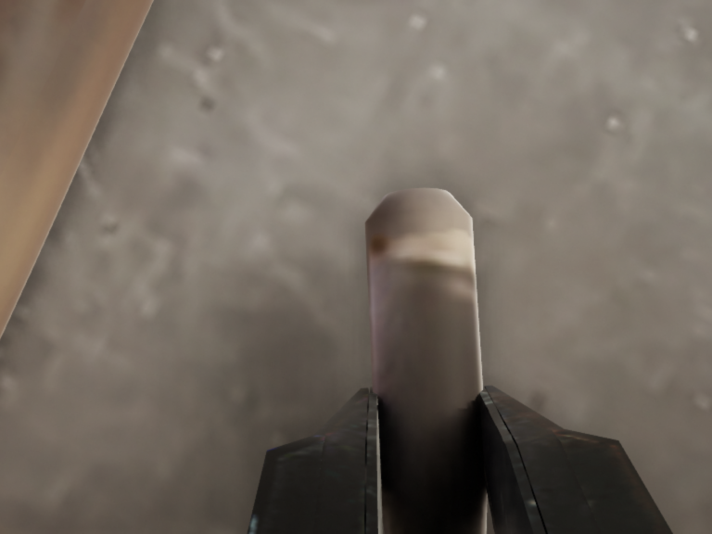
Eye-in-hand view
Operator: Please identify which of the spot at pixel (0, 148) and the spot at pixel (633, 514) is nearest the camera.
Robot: spot at pixel (633, 514)
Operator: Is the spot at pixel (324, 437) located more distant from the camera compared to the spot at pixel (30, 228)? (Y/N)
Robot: N.
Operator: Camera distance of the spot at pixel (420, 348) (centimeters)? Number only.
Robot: 12.7
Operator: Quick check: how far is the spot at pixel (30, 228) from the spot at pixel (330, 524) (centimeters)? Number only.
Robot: 7.2
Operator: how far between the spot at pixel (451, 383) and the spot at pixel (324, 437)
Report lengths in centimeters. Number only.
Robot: 2.5
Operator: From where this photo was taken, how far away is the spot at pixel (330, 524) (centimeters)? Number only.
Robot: 8.8
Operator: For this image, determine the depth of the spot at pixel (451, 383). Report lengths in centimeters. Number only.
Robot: 12.6
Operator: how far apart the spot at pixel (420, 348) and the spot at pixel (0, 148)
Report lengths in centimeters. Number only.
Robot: 6.4
